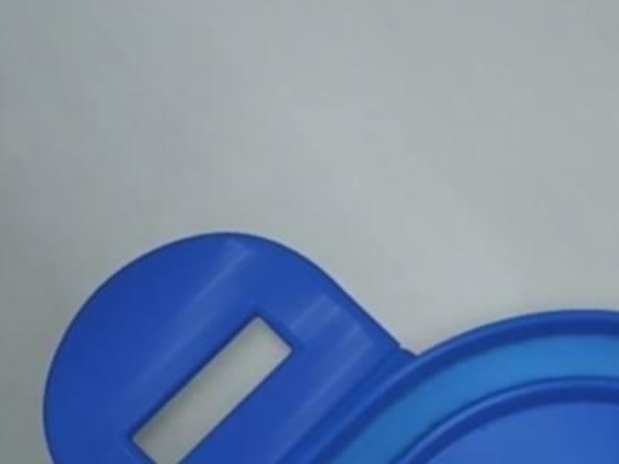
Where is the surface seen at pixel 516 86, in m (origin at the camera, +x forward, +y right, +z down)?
(0.160, 0.023, -0.016)

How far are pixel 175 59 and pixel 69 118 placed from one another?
0.01 meters

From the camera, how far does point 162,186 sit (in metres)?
0.16

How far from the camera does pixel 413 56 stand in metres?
0.16

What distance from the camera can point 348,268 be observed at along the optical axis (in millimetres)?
156

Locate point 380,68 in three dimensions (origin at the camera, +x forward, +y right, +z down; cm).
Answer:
(16.2, 0.8, -1.8)

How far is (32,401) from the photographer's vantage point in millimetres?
156

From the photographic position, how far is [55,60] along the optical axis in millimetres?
167

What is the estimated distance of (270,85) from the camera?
0.535 ft

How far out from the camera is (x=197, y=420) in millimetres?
153

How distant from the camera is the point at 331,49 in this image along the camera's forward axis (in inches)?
6.43

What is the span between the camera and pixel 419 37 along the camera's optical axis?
0.16m

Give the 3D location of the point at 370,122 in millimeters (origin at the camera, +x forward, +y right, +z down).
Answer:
(160, 7, -12)
